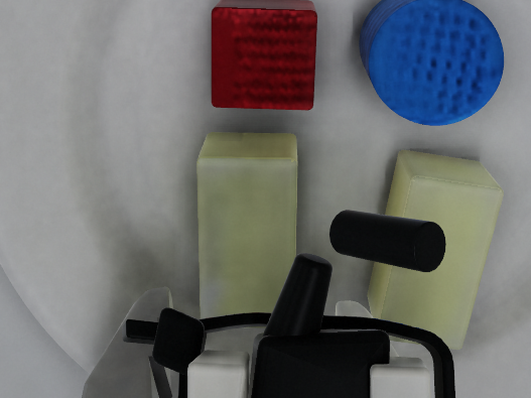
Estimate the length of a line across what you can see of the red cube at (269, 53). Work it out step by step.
Real size ~ 2.0 cm
Edges: (211, 52), (315, 55)
Size in pixels = sqrt((315 - 211)**2 + (55 - 52)**2) = 104 px
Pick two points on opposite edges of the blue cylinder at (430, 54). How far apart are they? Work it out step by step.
Real size ~ 2.6 cm
Edges: (372, 84), (492, 24)
Size in pixels = sqrt((492 - 372)**2 + (84 - 24)**2) = 134 px
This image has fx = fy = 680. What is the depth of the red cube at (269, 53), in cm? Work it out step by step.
Depth = focal length * real size / size in pixels = 680 * 2.0 / 104 = 13.1 cm
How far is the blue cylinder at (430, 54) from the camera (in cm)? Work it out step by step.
Depth = focal length * real size / size in pixels = 680 * 2.6 / 134 = 13.2 cm
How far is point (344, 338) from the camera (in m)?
0.063
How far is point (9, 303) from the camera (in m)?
0.172
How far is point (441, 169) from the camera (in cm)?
14.9
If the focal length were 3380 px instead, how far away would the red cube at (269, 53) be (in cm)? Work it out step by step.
Depth = focal length * real size / size in pixels = 3380 * 2.0 / 104 = 65.0 cm
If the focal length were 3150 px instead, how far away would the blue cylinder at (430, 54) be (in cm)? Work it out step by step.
Depth = focal length * real size / size in pixels = 3150 * 2.6 / 134 = 61.1 cm
